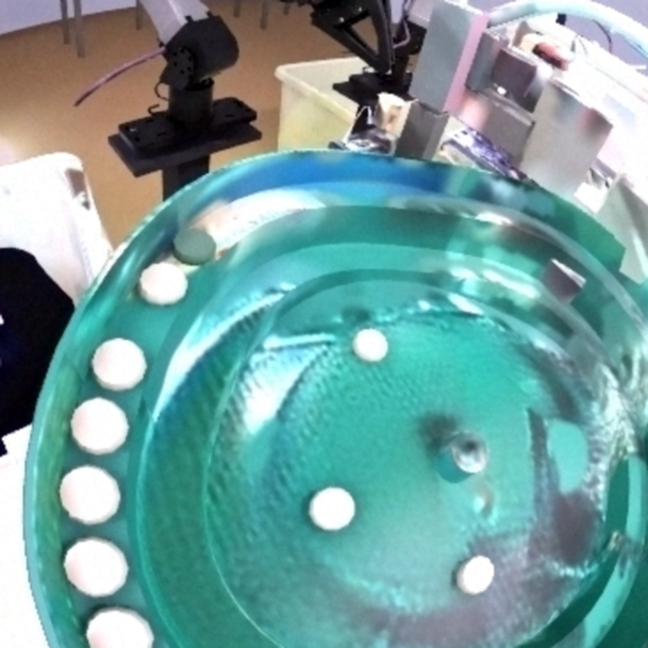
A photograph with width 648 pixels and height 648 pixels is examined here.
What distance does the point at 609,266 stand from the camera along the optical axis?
0.677 feet

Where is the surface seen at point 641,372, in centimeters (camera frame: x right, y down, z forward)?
(18.4, 3.8, 18.9)

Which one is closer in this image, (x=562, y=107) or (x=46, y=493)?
(x=46, y=493)

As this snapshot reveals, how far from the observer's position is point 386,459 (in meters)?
0.16

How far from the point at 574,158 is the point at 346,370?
7.32 inches

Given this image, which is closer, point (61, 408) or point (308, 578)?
point (61, 408)

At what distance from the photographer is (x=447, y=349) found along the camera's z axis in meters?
0.20

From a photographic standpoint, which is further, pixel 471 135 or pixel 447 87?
pixel 471 135

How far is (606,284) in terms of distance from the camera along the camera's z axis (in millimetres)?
200

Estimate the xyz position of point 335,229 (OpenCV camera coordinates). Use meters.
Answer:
(0.006, -0.046, 0.197)

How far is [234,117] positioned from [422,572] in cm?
56.3

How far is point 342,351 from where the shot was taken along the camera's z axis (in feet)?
0.59

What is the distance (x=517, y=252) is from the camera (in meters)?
0.21

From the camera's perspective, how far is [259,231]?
15.8cm

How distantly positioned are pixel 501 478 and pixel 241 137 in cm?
54.5

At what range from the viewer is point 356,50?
1.036 feet

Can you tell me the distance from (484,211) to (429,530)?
15.8cm

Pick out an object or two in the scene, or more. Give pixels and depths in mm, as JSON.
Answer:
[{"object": "white button", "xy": [94, 555], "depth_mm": 78}, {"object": "button feeder mechanism", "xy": [475, 54], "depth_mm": 191}]
